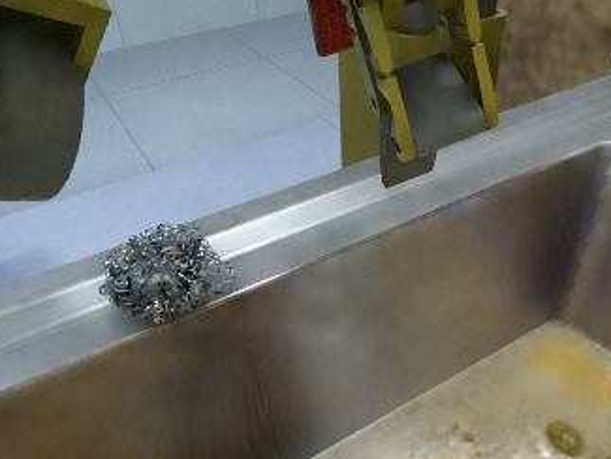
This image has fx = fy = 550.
Could you estimate how far the spot at (555, 15) is from the camera?
A. 98 inches
B. 47 inches
B
What's the camera's distance to the grey steel wool scrubber at (160, 277)?
A. 22 inches
B. 10 inches
C. 47 inches
D. 5 inches
B
what depth is the spot at (596, 202) at
A. 52 inches
B. 29 inches
C. 93 inches
D. 16 inches
D
please estimate depth for the spot at (234, 320)
A. 20 inches
B. 12 inches
C. 35 inches
D. 7 inches
B
